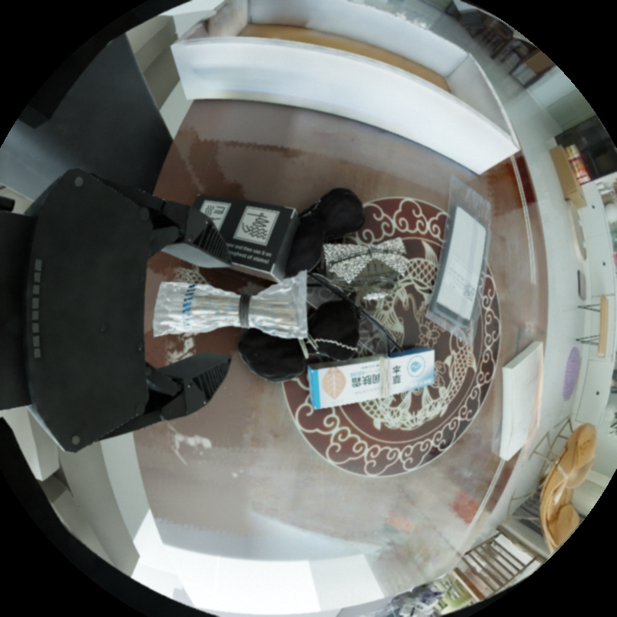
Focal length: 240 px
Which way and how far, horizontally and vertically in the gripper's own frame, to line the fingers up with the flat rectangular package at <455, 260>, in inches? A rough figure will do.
right: 10 inches, up: 3 inches
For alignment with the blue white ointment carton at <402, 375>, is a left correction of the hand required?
nope
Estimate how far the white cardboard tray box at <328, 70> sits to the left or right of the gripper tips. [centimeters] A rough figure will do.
right: 9 centimeters
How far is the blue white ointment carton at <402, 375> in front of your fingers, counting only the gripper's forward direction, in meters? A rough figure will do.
0.08 meters
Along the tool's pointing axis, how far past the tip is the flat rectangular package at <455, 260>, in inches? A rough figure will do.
5 inches
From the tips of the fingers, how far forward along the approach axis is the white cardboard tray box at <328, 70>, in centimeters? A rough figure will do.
1 centimeter
